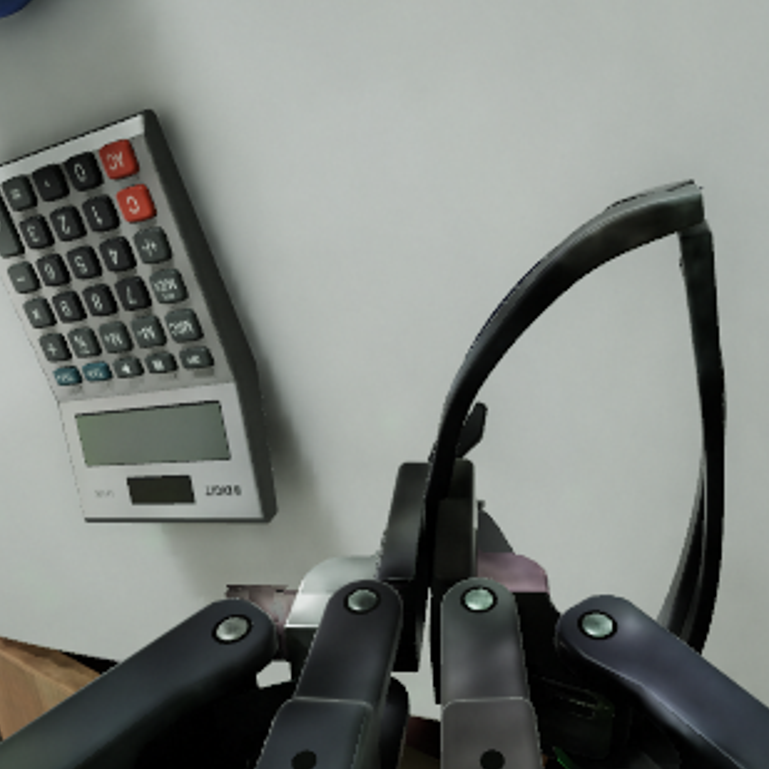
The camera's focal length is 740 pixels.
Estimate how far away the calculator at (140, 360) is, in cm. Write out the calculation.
Real size ≈ 14.0 cm
Endpoints: (59, 141), (200, 522)
Size in the image = √((200 - 59)² + (522 - 141)²) = 406 px
Distance = focal length · real size / size in the image = 740 · 14.0 / 406 = 25.5 cm
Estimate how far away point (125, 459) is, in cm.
28.7
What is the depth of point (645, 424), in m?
0.217
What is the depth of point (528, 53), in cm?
18.4
